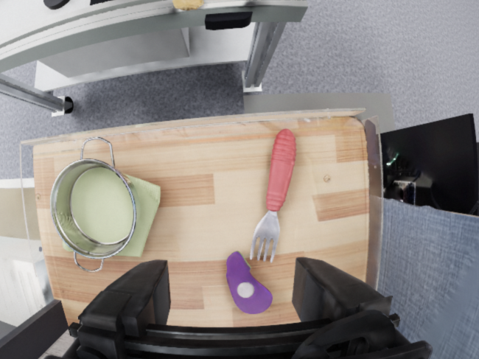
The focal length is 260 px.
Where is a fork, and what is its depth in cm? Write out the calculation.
Location: (278, 168)
Opposite edges: (265, 238), (289, 129)
Size in the image = √((289 - 265)² + (238 - 129)²) = 112 px
Physical size ≈ 10.9 cm
Distance from the camera = focal length × physical size / size in the image = 260 × 10.9 / 112 = 25.3 cm
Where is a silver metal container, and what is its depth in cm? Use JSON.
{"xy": [65, 220], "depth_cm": 23.1}
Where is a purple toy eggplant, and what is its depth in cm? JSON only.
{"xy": [248, 299], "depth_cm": 23.0}
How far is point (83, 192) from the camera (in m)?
0.24
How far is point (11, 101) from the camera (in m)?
0.79
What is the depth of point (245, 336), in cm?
6.2
